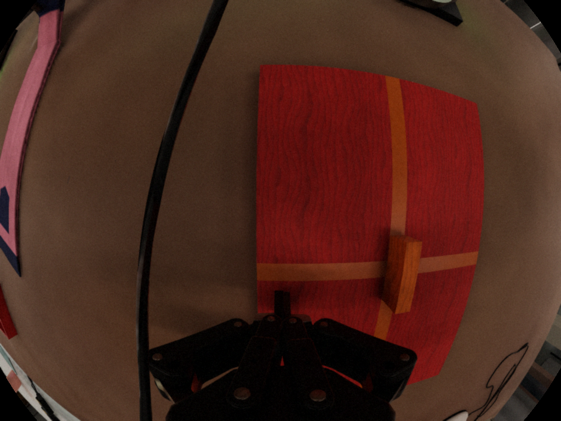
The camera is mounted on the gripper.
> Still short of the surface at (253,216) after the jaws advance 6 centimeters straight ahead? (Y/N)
N
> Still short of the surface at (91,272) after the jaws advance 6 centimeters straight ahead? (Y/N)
N
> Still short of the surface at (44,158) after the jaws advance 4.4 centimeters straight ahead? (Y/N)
N
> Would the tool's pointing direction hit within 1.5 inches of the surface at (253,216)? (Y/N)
N
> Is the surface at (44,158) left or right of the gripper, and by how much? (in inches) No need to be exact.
left by 13
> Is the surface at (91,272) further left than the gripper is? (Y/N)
Y
